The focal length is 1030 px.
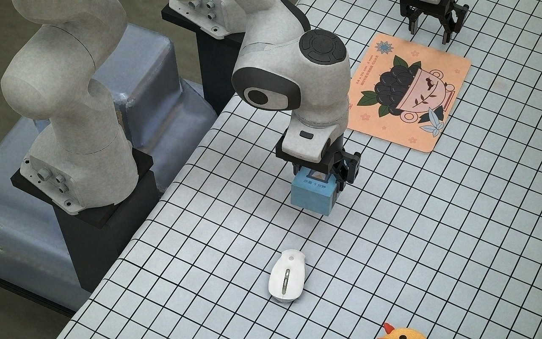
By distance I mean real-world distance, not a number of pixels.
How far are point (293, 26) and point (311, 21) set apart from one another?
57.5 cm

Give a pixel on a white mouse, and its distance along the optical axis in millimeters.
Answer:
(286, 268), 1753 millimeters

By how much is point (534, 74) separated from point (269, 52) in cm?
73.3

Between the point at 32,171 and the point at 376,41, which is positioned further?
the point at 376,41

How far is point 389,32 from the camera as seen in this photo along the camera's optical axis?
212.9 cm

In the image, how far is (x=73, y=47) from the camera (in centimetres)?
158.9

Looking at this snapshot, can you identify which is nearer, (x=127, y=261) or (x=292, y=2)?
(x=127, y=261)

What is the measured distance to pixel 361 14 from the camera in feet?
7.102

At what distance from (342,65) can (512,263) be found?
521 mm

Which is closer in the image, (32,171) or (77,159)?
(77,159)

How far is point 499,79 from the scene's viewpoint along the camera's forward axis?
6.697 ft

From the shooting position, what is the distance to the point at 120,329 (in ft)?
5.681

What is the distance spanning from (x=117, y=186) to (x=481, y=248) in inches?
25.81

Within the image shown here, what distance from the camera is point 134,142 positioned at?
2110 millimetres

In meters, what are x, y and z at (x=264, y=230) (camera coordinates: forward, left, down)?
(1.843, 0.011, 0.109)

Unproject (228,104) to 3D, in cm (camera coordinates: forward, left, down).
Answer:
(203.4, 8.3, -12.8)

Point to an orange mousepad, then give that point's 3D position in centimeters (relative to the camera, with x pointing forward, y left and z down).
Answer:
[408, 111], at (199.5, -26.7, -11.3)

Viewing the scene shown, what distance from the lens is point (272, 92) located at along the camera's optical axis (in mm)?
1536

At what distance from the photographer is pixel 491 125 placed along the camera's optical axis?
1970mm
